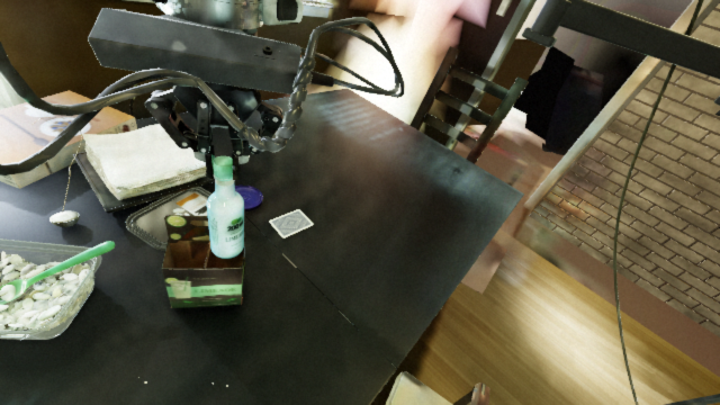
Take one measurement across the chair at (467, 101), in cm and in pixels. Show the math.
Physical span ≈ 40.3 cm
Edges: (432, 81), (501, 122)
Span in the image = √((501 − 432)² + (122 − 81)²) = 80 px
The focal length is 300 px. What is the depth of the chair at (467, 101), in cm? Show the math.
Distance = focal length × physical span / span in the image = 300 × 40.3 / 80 = 151.1 cm
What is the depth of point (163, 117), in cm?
30.6
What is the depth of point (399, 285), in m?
0.66
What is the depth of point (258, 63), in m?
0.21
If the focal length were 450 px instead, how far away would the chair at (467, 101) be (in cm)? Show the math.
Distance = focal length × physical span / span in the image = 450 × 40.3 / 80 = 226.7 cm
